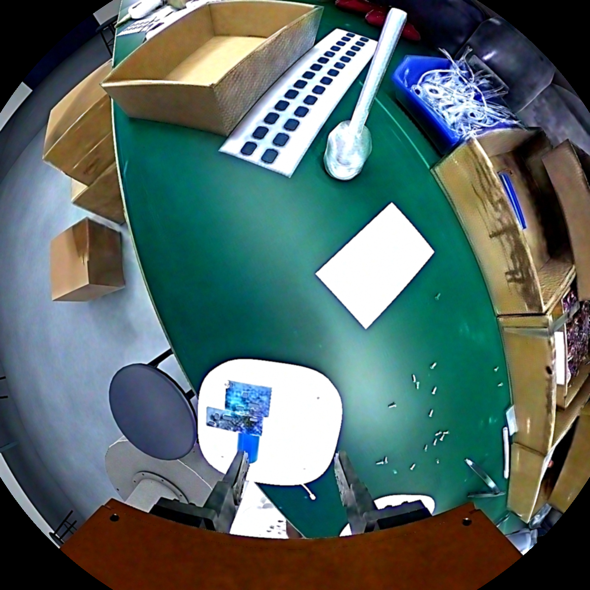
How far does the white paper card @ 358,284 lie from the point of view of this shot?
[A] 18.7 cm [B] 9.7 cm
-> [A]
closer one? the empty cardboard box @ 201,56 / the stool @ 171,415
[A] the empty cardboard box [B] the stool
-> [A]
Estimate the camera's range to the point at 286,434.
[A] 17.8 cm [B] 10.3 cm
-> [A]
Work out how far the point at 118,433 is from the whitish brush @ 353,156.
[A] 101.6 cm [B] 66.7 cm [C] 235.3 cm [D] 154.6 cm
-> [D]
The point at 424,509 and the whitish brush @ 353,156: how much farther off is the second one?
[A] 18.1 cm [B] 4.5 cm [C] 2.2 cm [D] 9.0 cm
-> [D]
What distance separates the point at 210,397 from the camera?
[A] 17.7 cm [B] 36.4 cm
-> [A]
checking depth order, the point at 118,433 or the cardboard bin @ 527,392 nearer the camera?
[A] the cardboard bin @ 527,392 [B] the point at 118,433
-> [A]
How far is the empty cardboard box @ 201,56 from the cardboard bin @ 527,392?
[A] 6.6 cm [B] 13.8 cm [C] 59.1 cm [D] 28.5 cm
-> [C]
